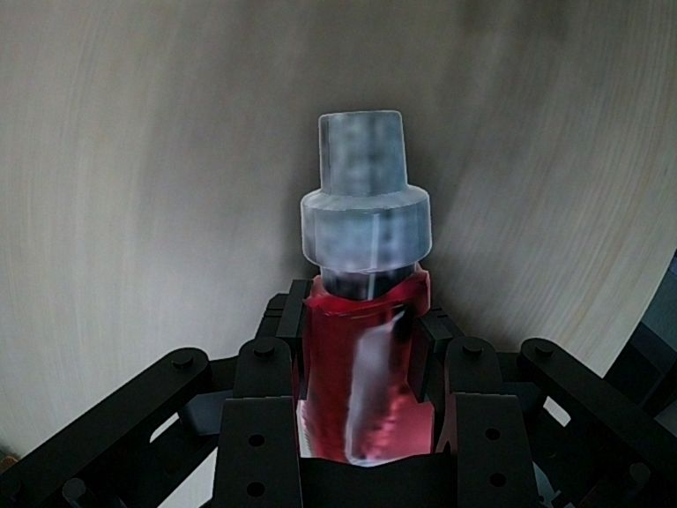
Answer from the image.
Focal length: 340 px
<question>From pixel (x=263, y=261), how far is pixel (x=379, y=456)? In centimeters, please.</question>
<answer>about 8.6 centimeters</answer>
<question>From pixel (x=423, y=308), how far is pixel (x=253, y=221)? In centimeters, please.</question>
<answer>about 6.6 centimeters</answer>
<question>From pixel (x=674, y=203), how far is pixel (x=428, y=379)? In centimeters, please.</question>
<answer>about 16.2 centimeters</answer>
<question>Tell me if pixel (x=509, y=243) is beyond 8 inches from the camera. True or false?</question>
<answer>false</answer>
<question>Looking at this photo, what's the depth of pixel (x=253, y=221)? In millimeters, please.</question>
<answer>about 120 millimeters</answer>
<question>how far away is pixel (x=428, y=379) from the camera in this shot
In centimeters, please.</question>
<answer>about 8.5 centimeters</answer>
